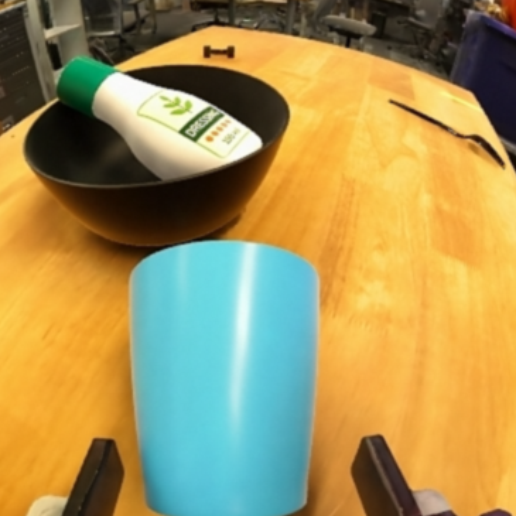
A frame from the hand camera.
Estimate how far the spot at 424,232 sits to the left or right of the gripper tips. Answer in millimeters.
Should be 144 mm right.
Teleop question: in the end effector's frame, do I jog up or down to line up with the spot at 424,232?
Move up.
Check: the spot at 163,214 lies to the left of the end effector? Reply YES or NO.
YES.
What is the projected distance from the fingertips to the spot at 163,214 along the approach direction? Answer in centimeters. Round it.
7 cm from the fingertips.
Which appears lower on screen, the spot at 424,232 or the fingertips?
The fingertips are lower in the photo.
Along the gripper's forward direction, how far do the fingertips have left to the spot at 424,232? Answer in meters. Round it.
About 0.12 m.
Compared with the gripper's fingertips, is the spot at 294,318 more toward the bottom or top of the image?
The spot at 294,318 is closer to the top edge than the gripper's fingertips.
